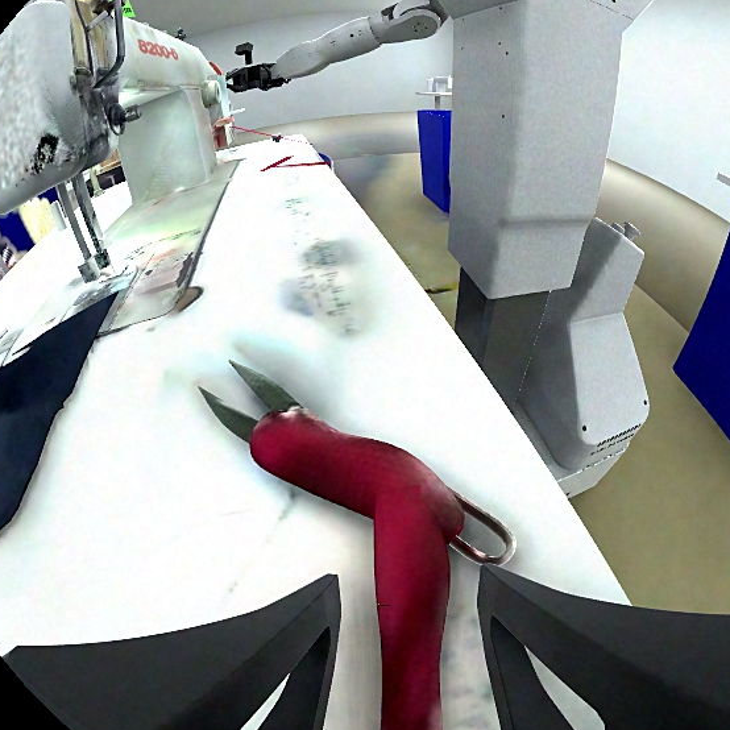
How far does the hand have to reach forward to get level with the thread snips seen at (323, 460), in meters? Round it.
0.03 meters
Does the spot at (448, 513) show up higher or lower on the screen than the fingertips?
Higher
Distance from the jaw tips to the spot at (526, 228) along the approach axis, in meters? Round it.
0.33 meters
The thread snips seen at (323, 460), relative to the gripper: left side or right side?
Left
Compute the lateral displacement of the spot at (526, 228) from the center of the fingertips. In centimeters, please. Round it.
Right by 16 centimeters
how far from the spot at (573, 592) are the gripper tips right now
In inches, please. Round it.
2 inches
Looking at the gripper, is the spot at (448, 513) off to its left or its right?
Right
